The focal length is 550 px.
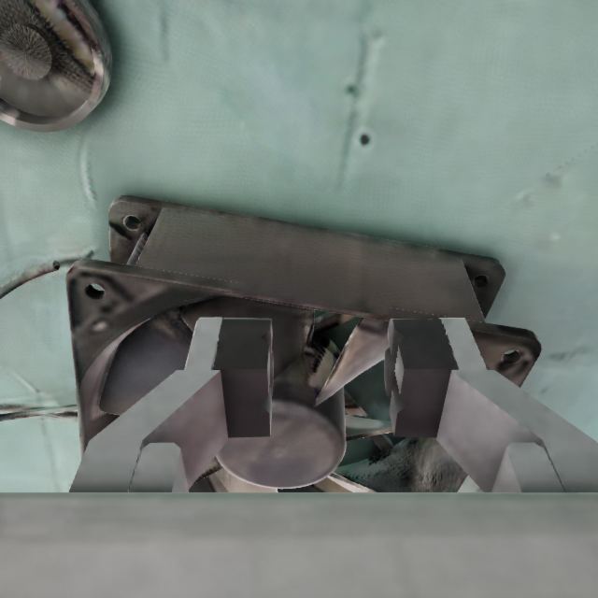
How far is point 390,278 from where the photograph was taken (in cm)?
14.8

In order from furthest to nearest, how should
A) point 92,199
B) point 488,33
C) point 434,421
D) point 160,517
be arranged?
point 92,199
point 488,33
point 434,421
point 160,517

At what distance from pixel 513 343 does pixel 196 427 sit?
85mm

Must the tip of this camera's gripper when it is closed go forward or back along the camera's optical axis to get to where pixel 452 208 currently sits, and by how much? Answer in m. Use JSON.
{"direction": "forward", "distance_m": 0.044}

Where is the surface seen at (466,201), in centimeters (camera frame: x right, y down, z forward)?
(4.8, -2.8, 15.8)

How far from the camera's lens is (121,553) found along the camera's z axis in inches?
2.27

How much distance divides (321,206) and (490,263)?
0.05 meters

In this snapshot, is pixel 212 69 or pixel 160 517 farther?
pixel 212 69

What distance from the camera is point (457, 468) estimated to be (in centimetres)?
17.6

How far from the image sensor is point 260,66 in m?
0.14

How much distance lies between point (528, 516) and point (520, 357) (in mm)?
86

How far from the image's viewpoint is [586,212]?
0.16m

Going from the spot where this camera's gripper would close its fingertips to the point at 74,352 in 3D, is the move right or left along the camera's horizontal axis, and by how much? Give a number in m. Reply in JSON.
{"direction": "left", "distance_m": 0.065}

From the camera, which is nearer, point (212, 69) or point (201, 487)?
point (212, 69)

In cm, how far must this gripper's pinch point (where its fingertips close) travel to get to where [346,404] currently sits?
9.4

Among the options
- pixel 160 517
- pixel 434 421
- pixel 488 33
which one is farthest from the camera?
pixel 488 33

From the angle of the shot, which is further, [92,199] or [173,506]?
[92,199]

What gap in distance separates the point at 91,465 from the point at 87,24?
0.324ft

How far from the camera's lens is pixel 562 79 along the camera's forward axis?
13.8 cm

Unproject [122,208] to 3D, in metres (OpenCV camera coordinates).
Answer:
(-0.050, -0.026, 0.157)

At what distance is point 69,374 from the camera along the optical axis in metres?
0.20

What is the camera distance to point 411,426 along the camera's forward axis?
10.4cm

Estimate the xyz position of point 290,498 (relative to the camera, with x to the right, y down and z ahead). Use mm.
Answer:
(-1, 24, 65)

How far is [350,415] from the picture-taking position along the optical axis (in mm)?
208

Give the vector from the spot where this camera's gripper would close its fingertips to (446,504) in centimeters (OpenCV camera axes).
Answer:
(1.1, 1.5, -5.2)

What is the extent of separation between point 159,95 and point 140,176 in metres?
0.02
